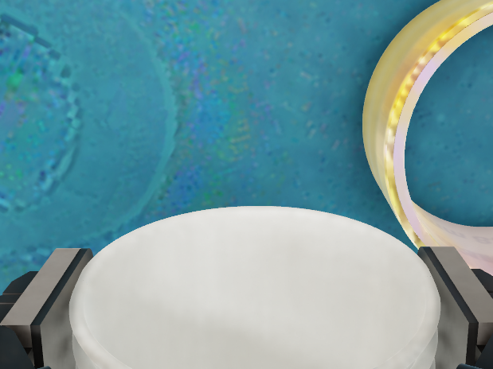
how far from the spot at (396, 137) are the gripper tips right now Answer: 0.071 m.
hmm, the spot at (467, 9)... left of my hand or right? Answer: Right.
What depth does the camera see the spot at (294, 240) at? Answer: 0.172 m.
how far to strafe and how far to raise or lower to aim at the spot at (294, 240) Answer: 0.009 m right / 0.004 m up.
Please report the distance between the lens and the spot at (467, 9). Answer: 0.200 m.
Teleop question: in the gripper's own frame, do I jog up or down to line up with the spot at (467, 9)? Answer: Up.
